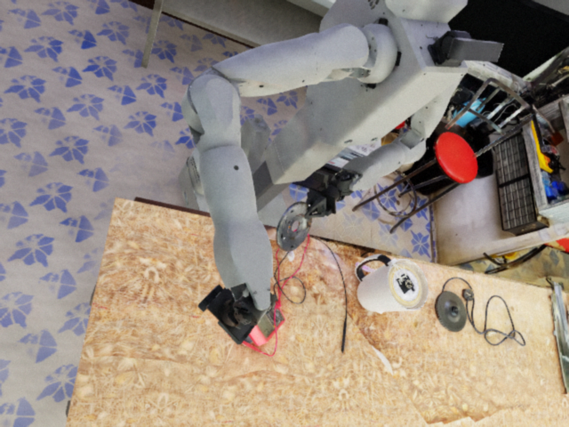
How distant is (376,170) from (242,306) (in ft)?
2.846

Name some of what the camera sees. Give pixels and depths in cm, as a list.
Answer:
- white kettle (406, 285): 135.0 cm
- black kettle power stand (452, 318): 164.4 cm
- red stool (450, 155): 243.9 cm
- black power cord (469, 296): 172.9 cm

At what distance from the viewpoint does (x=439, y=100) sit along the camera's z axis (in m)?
1.450

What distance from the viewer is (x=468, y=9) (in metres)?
2.093

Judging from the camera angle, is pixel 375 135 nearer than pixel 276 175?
Yes

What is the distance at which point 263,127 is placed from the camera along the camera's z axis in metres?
2.004

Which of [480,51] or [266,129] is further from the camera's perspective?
[266,129]

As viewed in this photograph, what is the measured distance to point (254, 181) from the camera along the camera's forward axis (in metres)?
2.012

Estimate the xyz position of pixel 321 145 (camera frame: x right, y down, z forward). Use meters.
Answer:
(0.133, -0.245, 1.546)

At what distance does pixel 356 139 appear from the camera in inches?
55.67

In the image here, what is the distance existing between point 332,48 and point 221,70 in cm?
30.0

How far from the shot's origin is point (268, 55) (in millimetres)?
962

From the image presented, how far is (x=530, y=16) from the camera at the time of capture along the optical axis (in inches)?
83.29

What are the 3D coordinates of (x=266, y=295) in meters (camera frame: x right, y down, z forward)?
(-0.035, 0.156, 0.815)

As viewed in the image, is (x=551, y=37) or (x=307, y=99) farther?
(x=551, y=37)

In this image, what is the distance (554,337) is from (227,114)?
1.816 metres

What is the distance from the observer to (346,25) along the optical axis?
109.5 centimetres

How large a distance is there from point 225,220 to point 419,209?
2.177m
